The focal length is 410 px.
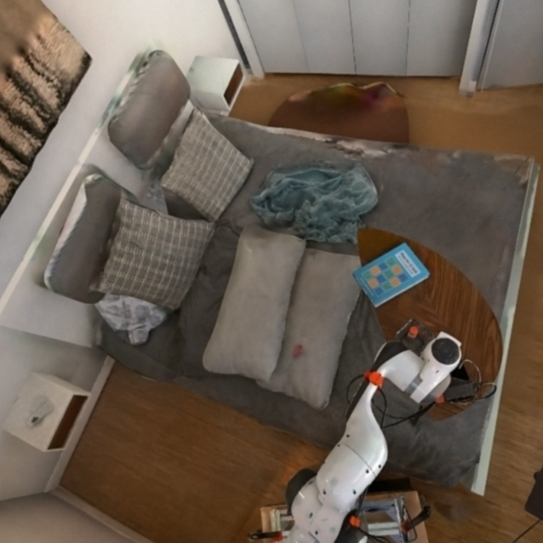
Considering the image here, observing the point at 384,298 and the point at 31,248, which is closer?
the point at 384,298

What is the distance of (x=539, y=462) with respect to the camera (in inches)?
80.79

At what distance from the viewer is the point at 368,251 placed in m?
1.627

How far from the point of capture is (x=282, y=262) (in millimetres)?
1982

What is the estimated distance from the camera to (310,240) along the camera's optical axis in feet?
7.302

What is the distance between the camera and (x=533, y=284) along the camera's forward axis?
233.1 centimetres

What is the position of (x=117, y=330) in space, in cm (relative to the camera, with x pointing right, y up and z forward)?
(-84.3, -32.2, 229.4)

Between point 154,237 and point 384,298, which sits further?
point 154,237

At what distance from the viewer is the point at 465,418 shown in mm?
1760

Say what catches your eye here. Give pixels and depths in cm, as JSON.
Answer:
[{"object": "book", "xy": [399, 266], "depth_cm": 154.1}, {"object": "grey patterned pillow", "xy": [156, 255], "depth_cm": 208.1}, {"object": "teal blanket", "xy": [323, 193], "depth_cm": 224.3}, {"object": "light grey pillow", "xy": [252, 311], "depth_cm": 188.4}]

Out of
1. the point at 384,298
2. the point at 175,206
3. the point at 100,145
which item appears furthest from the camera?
the point at 175,206

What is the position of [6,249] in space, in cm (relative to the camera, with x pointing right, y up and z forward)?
(-122.9, 10.2, 195.9)

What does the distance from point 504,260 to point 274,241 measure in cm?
112.1

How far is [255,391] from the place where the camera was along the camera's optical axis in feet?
6.783

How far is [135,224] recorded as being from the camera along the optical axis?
2.017 metres

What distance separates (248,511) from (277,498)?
176 mm

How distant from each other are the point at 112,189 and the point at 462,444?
6.603 ft

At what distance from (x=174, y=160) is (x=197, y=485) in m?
1.876
